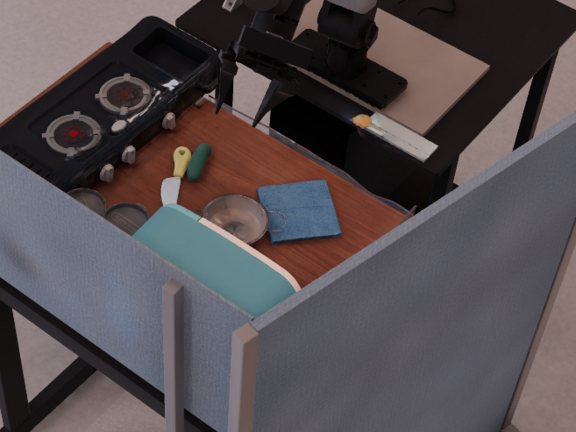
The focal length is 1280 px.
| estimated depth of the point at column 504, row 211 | 1.77 meters |
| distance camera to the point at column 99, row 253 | 1.63 meters |
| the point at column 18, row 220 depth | 1.72 meters |
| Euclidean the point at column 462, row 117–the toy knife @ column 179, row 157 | 0.46 meters |
